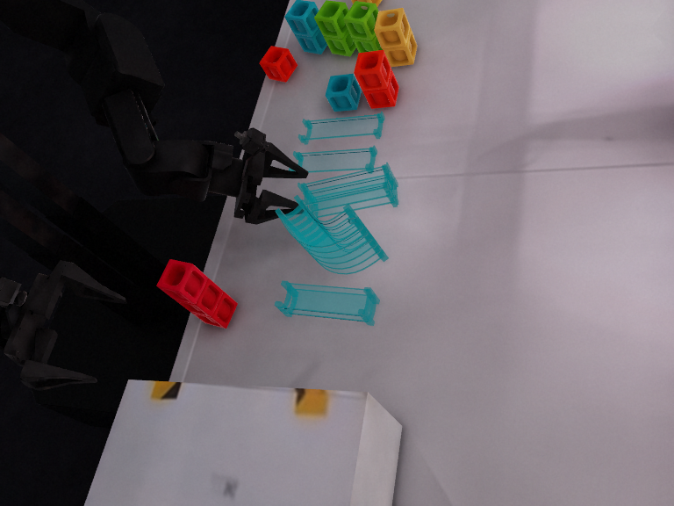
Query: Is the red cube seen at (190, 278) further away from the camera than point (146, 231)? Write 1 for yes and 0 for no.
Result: 0
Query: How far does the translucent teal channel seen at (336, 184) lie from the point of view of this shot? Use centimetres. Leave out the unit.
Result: 102.8
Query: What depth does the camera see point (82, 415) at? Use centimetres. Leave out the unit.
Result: 170.1
